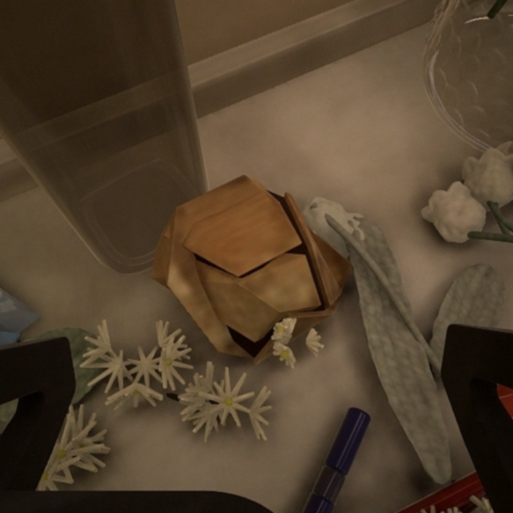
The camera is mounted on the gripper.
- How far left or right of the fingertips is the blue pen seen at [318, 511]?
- Right: 2.0 centimeters
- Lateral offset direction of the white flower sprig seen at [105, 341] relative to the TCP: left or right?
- Left
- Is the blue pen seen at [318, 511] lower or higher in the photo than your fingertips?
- Lower
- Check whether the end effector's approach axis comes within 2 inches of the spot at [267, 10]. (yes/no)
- No
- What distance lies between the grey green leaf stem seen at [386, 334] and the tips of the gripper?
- ~8.0 centimeters
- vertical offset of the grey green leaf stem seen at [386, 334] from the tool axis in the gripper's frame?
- Down: 2.4 centimeters
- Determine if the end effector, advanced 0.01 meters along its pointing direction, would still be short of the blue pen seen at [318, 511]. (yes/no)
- Yes
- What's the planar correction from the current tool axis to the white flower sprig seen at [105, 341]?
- Left: 5.6 centimeters, down: 2.2 centimeters
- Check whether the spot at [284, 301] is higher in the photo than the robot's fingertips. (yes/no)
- Yes
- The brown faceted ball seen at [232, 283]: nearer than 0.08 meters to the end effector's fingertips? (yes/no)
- Yes
